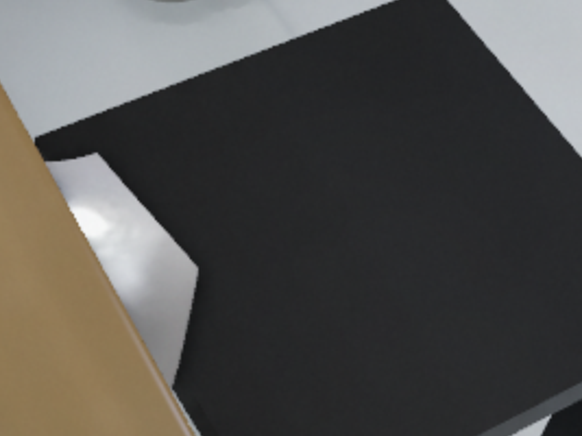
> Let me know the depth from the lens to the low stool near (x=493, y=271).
About 78.9 cm
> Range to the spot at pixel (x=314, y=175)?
About 81.1 cm
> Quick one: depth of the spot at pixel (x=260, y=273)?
About 77.0 cm
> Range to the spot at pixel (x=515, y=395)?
About 74.6 cm
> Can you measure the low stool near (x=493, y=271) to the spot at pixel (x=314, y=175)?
About 10.8 cm
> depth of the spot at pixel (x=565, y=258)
About 79.9 cm
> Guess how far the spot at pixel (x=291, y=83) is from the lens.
About 84.7 cm
